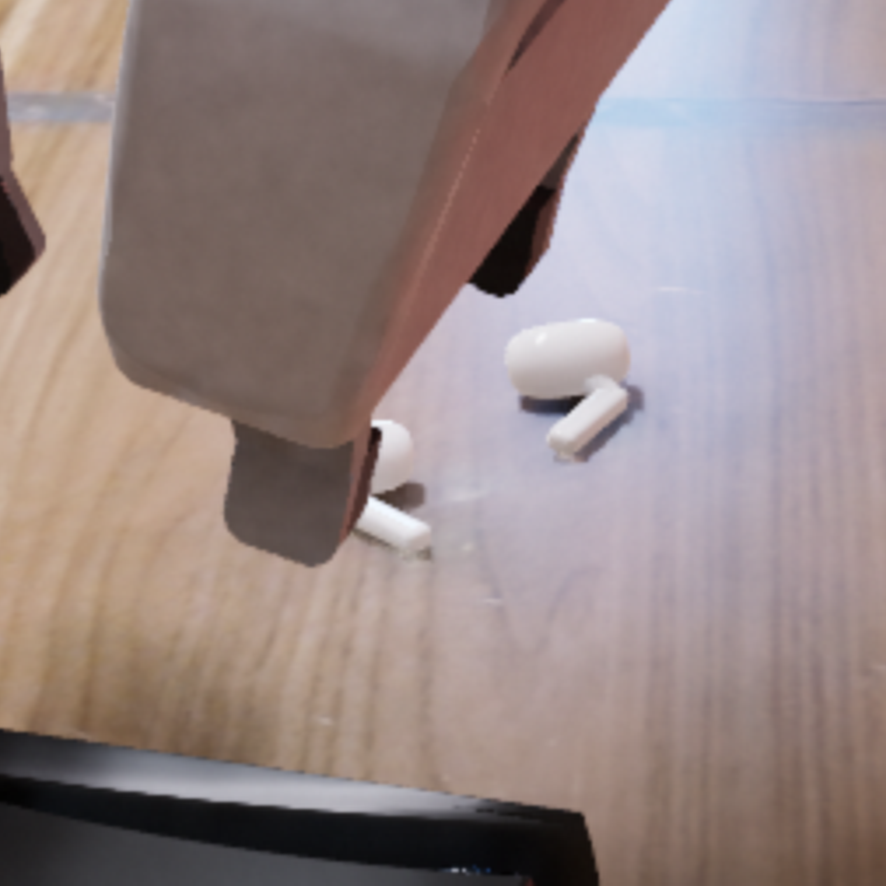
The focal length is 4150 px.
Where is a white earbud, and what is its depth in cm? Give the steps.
Position in the image: (586, 351)
Edges: (549, 326), (606, 423)
Span in the image = sqrt((606 - 549)**2 + (423 - 326)**2) = 113 px
Actual span ~ 2.5 cm
Depth = focal length * actual span / span in the image = 4150 * 2.5 / 113 = 91.8 cm
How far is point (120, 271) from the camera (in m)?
0.536
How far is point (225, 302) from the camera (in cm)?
53.2
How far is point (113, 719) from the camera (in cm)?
77.2
